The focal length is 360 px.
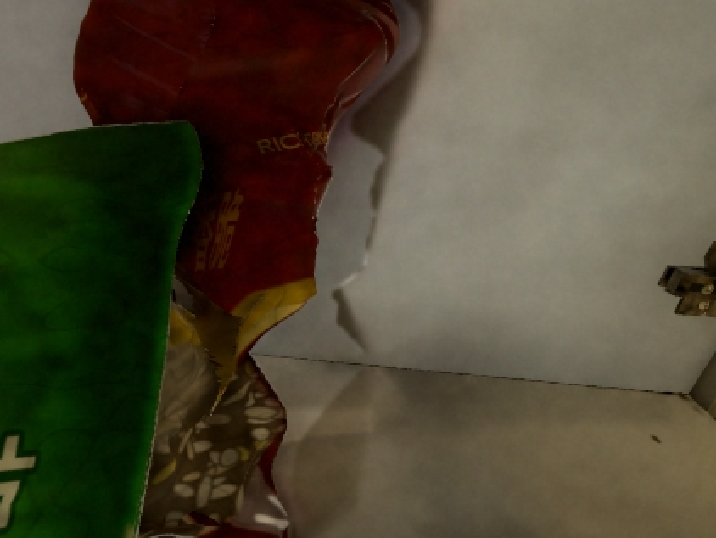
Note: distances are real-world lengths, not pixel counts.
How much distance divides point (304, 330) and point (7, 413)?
18.6cm

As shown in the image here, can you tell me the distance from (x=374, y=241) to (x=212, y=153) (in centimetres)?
12.2

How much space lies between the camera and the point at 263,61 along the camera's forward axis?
162 mm

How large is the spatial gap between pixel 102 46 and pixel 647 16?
0.930 ft

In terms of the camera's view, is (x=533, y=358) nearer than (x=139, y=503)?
No

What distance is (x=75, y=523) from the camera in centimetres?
12.6

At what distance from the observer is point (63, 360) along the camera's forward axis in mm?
133

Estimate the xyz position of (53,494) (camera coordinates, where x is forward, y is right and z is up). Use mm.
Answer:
(123, -103, -76)

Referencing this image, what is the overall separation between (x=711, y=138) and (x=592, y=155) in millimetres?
70

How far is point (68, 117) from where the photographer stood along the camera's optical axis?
22.2cm

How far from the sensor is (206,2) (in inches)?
5.98

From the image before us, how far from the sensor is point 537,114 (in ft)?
0.720

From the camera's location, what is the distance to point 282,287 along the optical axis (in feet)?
0.623

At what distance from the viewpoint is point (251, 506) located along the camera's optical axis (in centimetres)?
18.7

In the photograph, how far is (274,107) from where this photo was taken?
0.580ft

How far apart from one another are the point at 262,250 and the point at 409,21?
0.151m

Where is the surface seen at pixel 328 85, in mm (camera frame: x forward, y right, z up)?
(176, -15, 90)

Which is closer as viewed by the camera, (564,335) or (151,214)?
(151,214)

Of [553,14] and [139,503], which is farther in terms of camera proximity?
[553,14]

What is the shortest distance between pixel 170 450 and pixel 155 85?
0.175 m

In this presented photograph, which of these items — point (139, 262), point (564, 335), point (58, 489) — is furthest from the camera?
point (564, 335)

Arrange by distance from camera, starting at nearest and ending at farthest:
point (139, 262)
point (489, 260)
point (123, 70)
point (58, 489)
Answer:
point (58, 489) → point (139, 262) → point (123, 70) → point (489, 260)

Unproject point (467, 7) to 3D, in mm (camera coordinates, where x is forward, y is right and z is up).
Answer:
(196, 59, 143)
